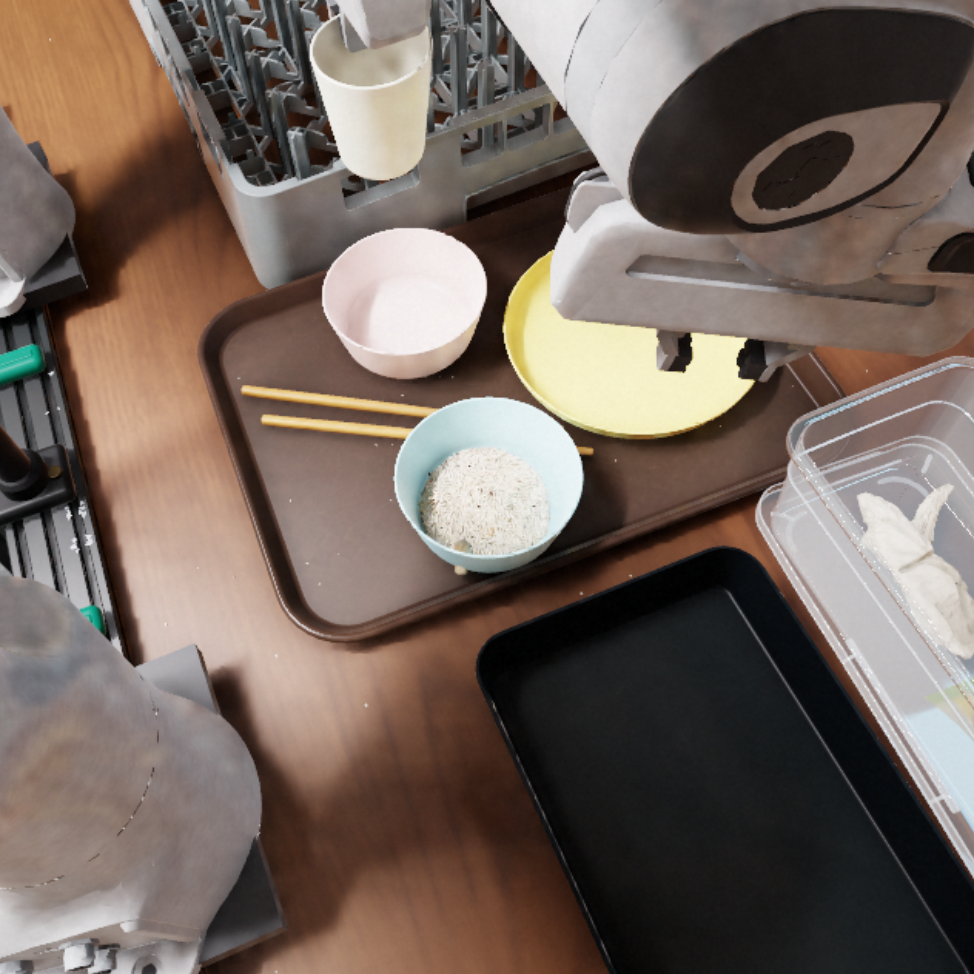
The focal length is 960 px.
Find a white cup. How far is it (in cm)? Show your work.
Location: (379, 145)
Edges: (322, 94), (428, 103)
Apparent size = sqrt((428 - 322)^2 + (103 - 94)^2) = 106 px
Physical size: about 6.7 cm
Depth = focal length * physical size / apparent size = 960 * 6.7 / 106 = 60.7 cm
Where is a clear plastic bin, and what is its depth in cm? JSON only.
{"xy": [817, 521], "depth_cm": 55.5}
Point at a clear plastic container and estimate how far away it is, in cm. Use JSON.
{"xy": [916, 755], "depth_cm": 54.4}
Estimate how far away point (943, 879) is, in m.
0.495
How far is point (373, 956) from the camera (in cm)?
52.7
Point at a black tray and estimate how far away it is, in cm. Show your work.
Location: (792, 831)
Edges: (579, 906), (895, 764)
Apparent size = sqrt((895 - 579)^2 + (906 - 764)^2) = 346 px
Physical size: about 18.5 cm
Depth = focal length * physical size / apparent size = 960 * 18.5 / 346 = 51.3 cm
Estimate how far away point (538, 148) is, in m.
0.753
